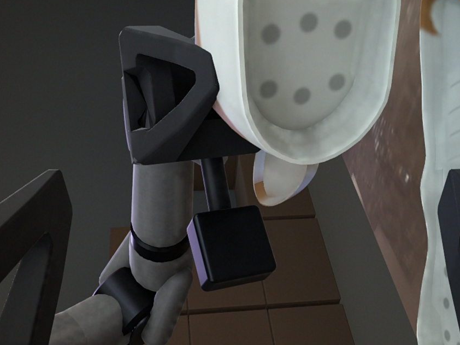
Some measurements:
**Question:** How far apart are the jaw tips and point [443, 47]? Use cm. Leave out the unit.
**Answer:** 31.0

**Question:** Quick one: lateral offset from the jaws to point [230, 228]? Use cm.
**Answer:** left by 1.3

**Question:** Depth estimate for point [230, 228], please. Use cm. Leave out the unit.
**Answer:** 31.9

